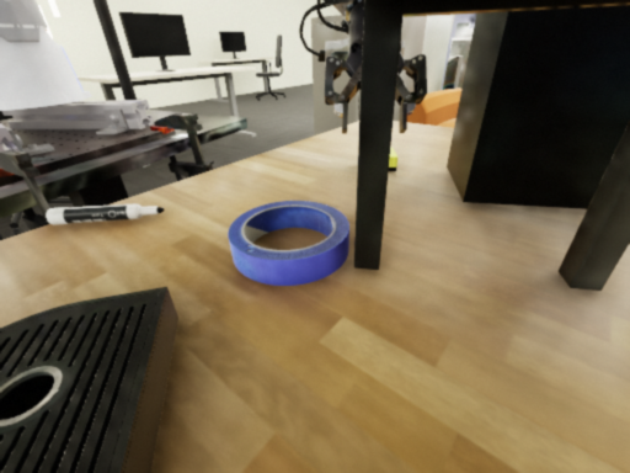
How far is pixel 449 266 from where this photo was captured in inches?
9.97

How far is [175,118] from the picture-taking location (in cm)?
56.4

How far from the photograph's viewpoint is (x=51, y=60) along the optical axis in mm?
482

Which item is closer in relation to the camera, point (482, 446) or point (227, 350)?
point (482, 446)

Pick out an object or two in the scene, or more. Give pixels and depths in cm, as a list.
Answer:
- drip tray grate [19,366]: 14.7 cm
- blue tape roll [318,256]: 23.0 cm
- white marker [86,212]: 32.8 cm

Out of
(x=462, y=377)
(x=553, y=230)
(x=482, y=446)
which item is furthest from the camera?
(x=553, y=230)

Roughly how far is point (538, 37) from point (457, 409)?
0.984 ft

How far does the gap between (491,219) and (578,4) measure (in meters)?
0.20

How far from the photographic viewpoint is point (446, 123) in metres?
2.00

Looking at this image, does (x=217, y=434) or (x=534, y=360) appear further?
(x=534, y=360)

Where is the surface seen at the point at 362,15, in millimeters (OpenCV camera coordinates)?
(65, -303, 424)

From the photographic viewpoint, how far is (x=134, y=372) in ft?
0.47

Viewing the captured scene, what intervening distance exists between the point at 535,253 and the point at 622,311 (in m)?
0.07

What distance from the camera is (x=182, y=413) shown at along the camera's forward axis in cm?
15.7

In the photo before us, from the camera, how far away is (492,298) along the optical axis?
0.722 ft

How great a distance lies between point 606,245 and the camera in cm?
20.4

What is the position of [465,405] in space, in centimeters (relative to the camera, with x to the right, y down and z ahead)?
(7.6, 8.5, 15.6)

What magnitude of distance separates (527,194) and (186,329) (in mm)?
351
